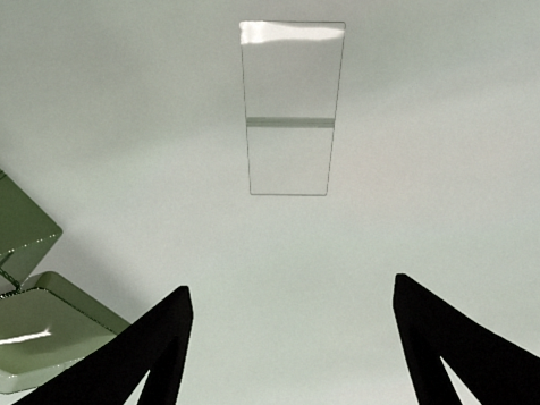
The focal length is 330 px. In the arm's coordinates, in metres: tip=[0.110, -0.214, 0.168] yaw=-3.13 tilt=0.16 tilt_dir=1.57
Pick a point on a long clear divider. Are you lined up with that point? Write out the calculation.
Long clear divider: pixel (293, 109)
Spot straight below the gripper: (288, 149)
Error right in the picture ≈ 0.003 m
Error up in the picture ≈ 0.026 m
Picture right, in the arm's axes = (cos(yaw), sin(yaw)) = (cos(-3.13), sin(-3.13)) = (-1.000, -0.012)
Picture up, in the arm's axes = (-sin(yaw), cos(yaw)) = (0.012, -1.000)
Move = error right · picture right + error up · picture up = 0.003 · (-1.000, -0.012) + 0.026 · (0.012, -1.000) = (-0.003, -0.026) m
Goal = tip + move = (0.110, -0.214) + (-0.003, -0.026) = (0.107, -0.240) m
Length of the move = √((-0.003)² + (-0.026)²) = 0.026 m
Lined up (within 0.02 m)? 0.026 ≥ 0.02, so no
